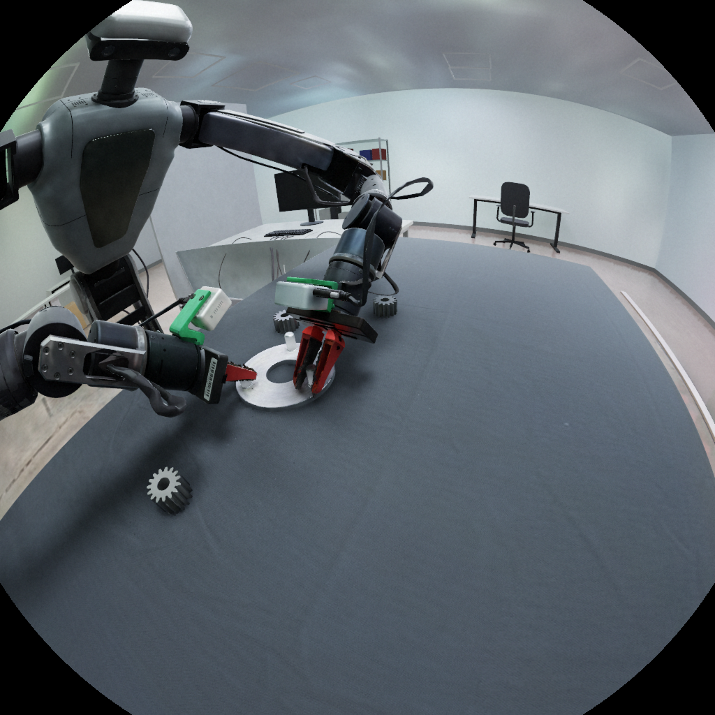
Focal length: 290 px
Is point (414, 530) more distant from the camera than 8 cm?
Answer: yes
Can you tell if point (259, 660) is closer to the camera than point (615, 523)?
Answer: yes
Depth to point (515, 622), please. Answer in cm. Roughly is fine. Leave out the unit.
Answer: 13
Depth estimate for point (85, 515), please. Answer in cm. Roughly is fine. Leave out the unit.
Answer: 19
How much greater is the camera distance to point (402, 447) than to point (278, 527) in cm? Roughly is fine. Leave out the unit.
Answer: 6
